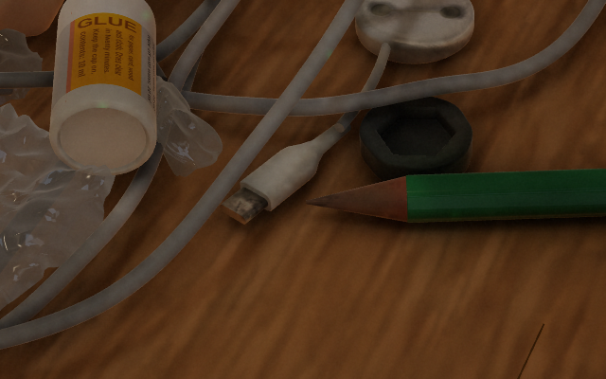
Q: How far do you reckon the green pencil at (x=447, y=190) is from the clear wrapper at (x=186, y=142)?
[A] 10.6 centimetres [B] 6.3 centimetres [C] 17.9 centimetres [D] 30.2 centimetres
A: [B]
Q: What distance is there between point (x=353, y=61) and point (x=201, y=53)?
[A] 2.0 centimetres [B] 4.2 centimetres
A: [B]
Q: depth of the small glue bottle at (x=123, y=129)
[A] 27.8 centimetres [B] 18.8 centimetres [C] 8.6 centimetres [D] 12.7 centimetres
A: [A]
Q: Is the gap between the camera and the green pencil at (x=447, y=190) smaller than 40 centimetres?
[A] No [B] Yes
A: [B]
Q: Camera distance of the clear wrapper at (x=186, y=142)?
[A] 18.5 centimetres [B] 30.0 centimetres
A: [B]
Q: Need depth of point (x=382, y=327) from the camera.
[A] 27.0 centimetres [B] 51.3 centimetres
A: [A]
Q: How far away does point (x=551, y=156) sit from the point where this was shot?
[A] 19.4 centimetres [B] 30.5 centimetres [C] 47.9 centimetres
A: [B]
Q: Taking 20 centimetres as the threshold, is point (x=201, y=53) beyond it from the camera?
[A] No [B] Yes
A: [B]
